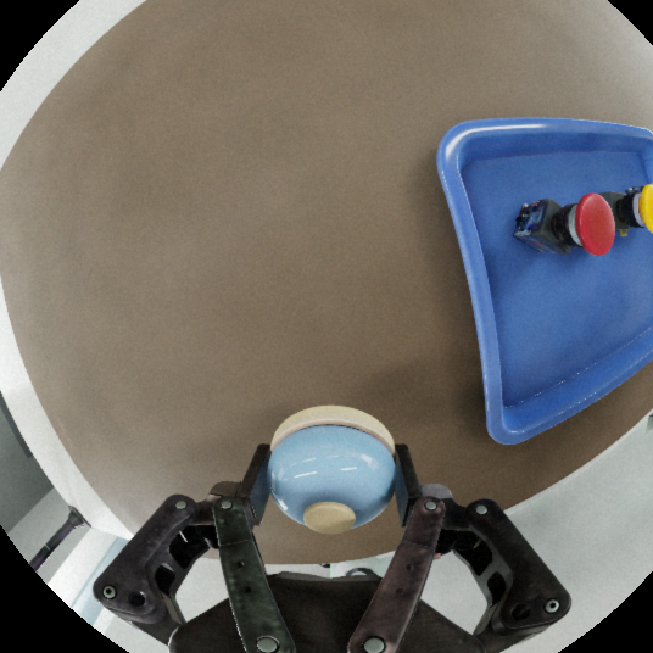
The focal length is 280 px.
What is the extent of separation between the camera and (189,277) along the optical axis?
0.206 metres

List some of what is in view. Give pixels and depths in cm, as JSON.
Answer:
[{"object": "light blue bell", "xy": [312, 451], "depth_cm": 10.3}, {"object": "yellow button", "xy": [631, 213], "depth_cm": 10.4}, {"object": "red button", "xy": [578, 222], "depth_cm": 10.1}]

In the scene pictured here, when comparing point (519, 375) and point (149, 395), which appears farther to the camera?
point (149, 395)

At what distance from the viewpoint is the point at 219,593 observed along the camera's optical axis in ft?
2.313

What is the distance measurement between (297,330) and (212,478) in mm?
204

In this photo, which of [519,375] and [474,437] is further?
[474,437]

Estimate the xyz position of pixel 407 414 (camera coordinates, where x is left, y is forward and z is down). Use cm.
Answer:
(-6.7, 22.2, 7.6)

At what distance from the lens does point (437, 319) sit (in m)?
0.200

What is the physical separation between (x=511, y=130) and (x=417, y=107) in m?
0.073

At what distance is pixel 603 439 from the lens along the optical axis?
0.221 metres

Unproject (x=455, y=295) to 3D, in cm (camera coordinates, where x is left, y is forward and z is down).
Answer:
(-9.7, 19.4, -2.3)

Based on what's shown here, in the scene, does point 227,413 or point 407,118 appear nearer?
point 407,118

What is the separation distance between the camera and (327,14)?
134mm

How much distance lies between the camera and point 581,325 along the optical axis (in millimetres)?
186

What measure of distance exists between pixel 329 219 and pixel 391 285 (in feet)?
0.213

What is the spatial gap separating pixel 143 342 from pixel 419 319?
9.74 inches

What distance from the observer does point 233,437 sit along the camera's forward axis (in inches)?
9.52

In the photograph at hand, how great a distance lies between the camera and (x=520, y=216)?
16.5cm
